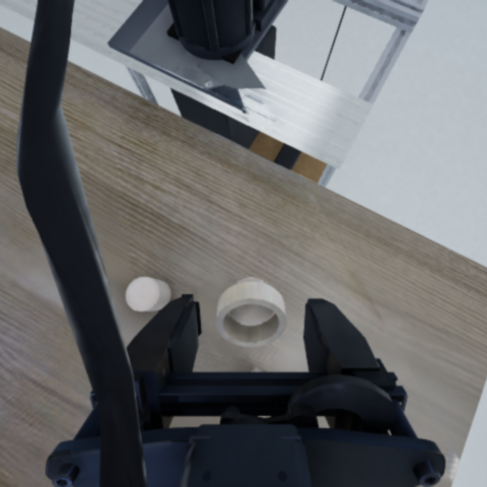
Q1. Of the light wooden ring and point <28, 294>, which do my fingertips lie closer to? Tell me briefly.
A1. the light wooden ring

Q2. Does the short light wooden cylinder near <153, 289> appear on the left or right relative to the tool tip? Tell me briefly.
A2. left

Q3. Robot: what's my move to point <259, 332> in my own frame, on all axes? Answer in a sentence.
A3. Head 4 mm right, 32 mm down and 32 mm forward.

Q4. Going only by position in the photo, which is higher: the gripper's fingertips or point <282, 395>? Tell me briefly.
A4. In the photo, the gripper's fingertips appear higher than point <282, 395>.

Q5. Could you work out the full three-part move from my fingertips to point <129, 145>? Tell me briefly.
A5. Estimate: 136 mm left, 84 mm up and 196 mm forward.

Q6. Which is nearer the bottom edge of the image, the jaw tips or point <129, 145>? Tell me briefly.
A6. The jaw tips are closer to the bottom edge than point <129, 145>.

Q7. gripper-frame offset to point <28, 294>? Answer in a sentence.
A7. In the end effector's own frame, reaching point <28, 294> takes a move of 214 mm left, 51 mm down and 113 mm forward.

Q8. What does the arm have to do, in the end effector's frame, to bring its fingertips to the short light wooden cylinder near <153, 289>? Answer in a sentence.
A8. The hand-frame displacement from the fingertips to the short light wooden cylinder near <153, 289> is 85 mm left, 33 mm down and 89 mm forward.

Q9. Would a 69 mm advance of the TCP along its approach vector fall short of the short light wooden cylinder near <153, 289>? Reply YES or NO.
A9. YES

